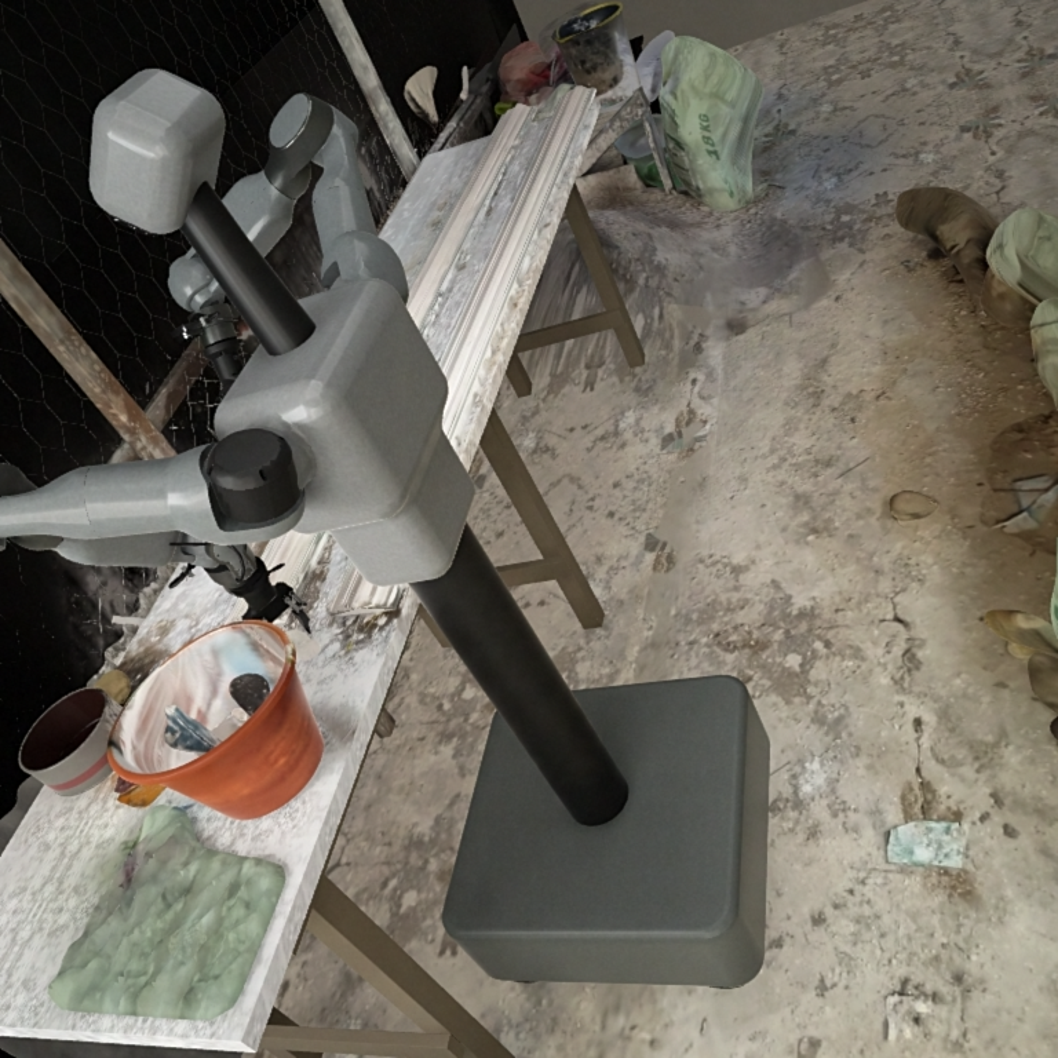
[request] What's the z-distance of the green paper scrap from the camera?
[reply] around 192 cm
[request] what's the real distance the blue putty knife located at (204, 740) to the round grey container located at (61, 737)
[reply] around 47 cm
